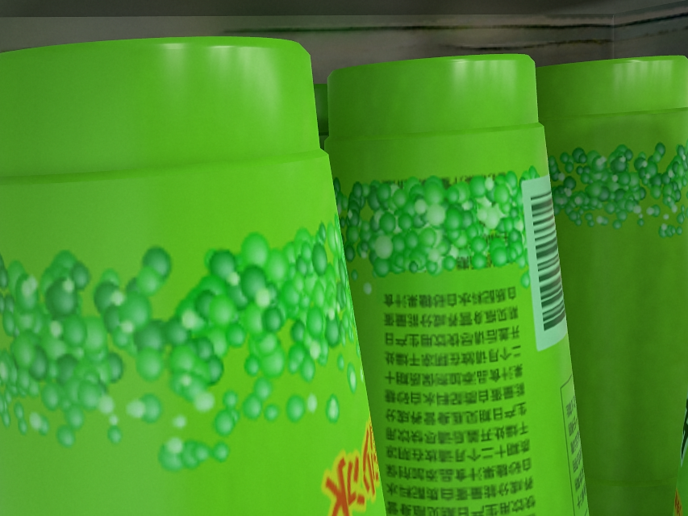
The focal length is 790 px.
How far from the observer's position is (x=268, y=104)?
0.335 ft

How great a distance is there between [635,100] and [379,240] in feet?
0.344

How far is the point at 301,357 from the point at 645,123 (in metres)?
0.165

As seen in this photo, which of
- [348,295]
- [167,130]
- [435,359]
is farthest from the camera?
[435,359]

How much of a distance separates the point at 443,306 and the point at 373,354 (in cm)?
1.9

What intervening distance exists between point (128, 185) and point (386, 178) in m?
0.085

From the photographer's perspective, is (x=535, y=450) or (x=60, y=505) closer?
(x=60, y=505)

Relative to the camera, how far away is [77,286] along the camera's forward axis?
0.310 ft

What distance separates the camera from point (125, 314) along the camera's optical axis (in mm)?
94

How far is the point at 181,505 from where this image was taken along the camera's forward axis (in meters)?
0.097

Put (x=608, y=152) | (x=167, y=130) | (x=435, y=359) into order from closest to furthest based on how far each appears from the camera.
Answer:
(x=167, y=130) → (x=435, y=359) → (x=608, y=152)

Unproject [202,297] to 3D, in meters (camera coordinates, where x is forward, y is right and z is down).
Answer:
(0.096, -0.017, 0.005)

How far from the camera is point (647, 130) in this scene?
0.758ft

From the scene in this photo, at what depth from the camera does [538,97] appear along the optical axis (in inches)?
9.70

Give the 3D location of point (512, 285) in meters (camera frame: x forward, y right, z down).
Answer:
(0.172, 0.037, 0.006)

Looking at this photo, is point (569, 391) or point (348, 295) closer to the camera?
point (348, 295)

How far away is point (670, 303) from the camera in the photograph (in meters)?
0.236

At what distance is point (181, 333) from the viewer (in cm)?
9.6

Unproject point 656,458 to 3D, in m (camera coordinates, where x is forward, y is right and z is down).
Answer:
(0.239, 0.094, 0.060)

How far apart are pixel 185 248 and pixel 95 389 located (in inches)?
0.80

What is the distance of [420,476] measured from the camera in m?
0.174

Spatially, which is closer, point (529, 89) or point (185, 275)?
point (185, 275)

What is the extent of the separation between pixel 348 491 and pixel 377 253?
0.071 metres
